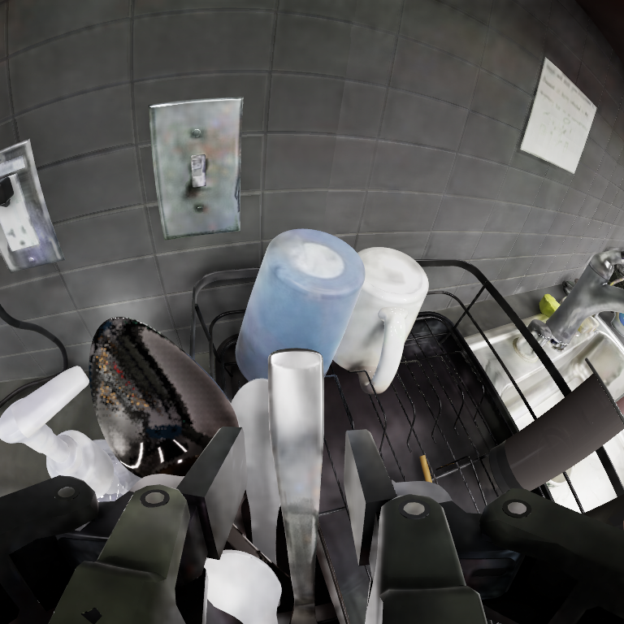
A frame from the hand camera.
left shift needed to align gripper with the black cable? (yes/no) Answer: yes
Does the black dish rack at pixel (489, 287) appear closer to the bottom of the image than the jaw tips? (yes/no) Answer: No.
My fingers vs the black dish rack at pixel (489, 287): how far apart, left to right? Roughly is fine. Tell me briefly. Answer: Probably 8 inches to the right.
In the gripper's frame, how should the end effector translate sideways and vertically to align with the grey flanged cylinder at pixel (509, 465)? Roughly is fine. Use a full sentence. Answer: It's 6 inches to the right and 3 inches down in the gripper's frame.
